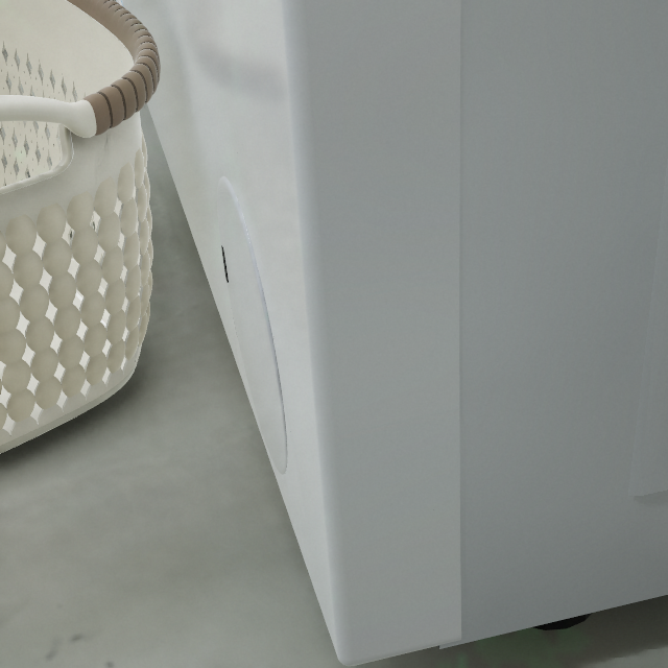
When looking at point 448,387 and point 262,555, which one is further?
point 262,555

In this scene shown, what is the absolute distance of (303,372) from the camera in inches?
13.44

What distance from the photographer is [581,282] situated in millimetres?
330

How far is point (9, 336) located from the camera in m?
0.49

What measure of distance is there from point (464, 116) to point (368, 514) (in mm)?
122

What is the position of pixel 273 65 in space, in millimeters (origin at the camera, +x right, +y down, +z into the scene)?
(-14, -64, 294)

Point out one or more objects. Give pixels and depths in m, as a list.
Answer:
- washer filter cover [232,241]: 0.439 m

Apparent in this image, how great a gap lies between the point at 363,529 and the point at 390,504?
0.037 ft

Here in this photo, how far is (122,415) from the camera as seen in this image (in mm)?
556

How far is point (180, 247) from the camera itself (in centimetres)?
67.7

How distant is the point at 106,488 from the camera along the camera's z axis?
51.5 cm

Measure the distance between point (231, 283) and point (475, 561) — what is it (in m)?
0.15

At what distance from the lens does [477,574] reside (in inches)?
15.05

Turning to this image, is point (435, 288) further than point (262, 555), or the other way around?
point (262, 555)

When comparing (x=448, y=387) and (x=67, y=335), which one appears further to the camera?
(x=67, y=335)

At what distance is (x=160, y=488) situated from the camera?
51.4cm

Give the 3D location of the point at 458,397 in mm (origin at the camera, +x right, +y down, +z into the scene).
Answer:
(34, 17, 340)

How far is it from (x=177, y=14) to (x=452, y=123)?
8.54 inches
